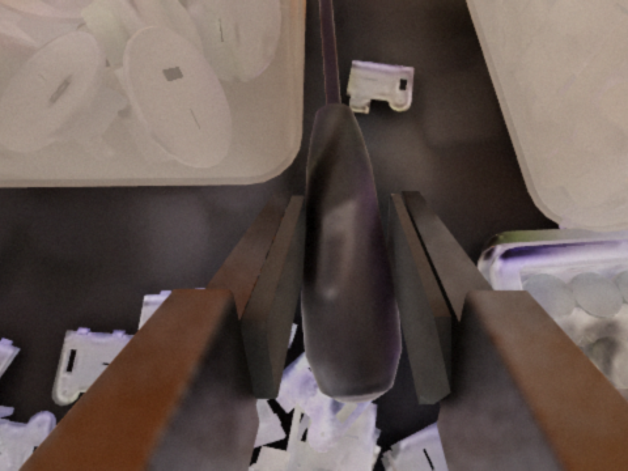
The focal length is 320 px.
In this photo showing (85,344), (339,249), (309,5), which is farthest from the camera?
(309,5)

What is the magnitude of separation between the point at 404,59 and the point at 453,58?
16mm

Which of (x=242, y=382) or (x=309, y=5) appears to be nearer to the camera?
(x=242, y=382)

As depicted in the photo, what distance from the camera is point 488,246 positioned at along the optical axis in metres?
0.08

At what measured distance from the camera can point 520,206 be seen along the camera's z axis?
90 millimetres

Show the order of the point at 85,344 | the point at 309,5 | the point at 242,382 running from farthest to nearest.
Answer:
1. the point at 309,5
2. the point at 85,344
3. the point at 242,382

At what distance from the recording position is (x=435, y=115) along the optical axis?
9.8 centimetres

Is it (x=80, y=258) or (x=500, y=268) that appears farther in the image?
(x=80, y=258)

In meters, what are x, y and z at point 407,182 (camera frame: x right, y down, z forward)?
(0.029, -0.016, 0.094)

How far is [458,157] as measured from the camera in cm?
9.5

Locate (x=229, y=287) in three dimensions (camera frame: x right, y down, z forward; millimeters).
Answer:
(-11, 7, 44)

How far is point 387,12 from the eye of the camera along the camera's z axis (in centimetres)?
10.8

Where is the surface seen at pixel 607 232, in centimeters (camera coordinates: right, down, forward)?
(7.5, -0.1, 7.6)

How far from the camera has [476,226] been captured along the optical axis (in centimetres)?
9.0

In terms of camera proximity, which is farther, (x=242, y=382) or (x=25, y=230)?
(x=25, y=230)

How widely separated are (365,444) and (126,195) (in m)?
0.10

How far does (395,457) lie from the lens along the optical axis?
2.94 inches

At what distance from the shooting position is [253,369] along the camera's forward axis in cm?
4.2

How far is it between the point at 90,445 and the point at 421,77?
0.11 meters

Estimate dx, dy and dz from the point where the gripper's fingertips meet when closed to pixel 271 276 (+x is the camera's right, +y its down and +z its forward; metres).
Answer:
(-0.014, 0.009, -0.031)

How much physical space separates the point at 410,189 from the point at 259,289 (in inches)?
2.57

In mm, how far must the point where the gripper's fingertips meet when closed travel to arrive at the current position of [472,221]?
41

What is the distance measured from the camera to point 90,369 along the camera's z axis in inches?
3.53

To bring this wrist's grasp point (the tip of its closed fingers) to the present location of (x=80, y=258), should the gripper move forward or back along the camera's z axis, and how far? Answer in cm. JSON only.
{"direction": "forward", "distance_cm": 2.1}

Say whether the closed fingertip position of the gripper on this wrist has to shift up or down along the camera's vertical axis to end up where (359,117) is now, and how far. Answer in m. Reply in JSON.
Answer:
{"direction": "up", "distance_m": 0.034}

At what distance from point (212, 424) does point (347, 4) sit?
0.418ft
